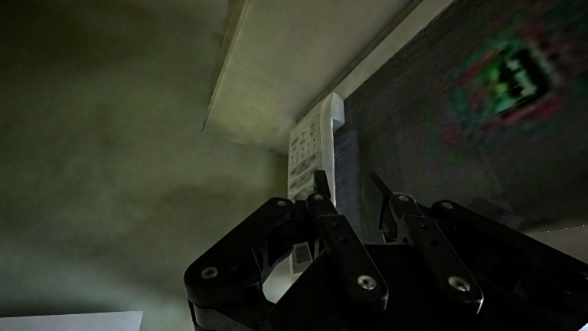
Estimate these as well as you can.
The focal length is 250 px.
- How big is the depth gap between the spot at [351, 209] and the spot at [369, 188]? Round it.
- Approx. 12 centimetres
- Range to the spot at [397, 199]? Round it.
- Approx. 12 centimetres
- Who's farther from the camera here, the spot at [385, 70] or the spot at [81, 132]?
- The spot at [81, 132]
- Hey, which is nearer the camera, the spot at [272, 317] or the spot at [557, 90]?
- The spot at [272, 317]
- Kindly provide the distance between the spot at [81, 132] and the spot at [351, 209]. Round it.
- Approx. 44 centimetres
